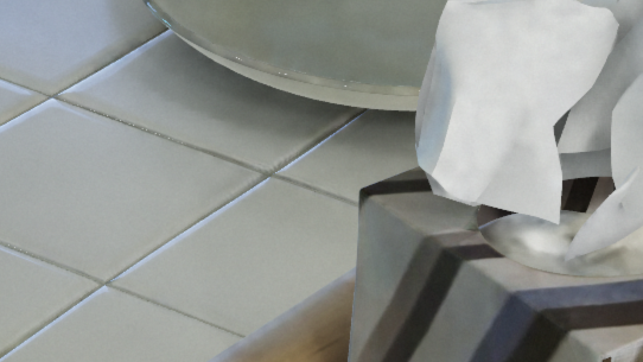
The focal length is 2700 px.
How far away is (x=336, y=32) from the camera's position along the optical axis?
1.20m

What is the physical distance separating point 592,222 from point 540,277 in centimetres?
2.4

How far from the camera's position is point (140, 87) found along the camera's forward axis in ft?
3.79

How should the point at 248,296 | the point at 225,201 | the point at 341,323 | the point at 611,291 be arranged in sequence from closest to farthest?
the point at 611,291
the point at 341,323
the point at 248,296
the point at 225,201

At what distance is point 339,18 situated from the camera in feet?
3.96

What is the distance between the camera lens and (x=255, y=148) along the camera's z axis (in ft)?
3.65

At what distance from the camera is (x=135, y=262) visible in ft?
3.38

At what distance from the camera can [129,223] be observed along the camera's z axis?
1.05 metres

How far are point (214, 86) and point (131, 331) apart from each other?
0.668 feet

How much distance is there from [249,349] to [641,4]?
0.17m

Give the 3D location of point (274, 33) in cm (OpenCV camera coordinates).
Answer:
(-2.1, -6.5, 119.0)

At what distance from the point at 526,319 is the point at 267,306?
0.833ft

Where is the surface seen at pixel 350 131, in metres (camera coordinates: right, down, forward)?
(0.012, -0.021, 1.131)

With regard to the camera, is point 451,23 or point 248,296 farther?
point 248,296

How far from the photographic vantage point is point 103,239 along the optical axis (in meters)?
1.04

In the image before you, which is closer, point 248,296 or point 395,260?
point 395,260

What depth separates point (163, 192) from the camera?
1.07 meters
